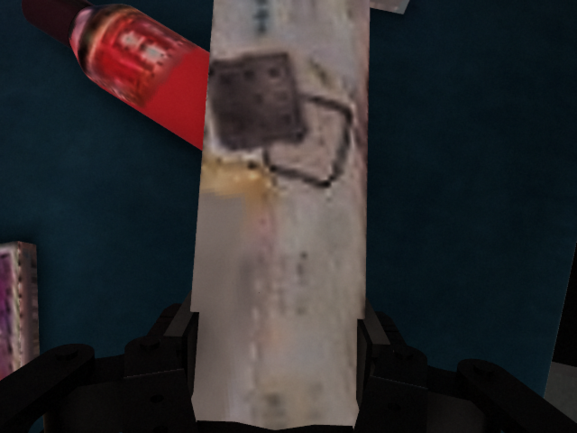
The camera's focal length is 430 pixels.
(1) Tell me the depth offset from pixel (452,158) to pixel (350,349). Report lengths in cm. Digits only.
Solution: -13.7
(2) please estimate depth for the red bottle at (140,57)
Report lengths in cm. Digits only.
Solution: 22.3
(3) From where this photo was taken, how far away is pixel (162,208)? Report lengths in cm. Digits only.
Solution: 25.8
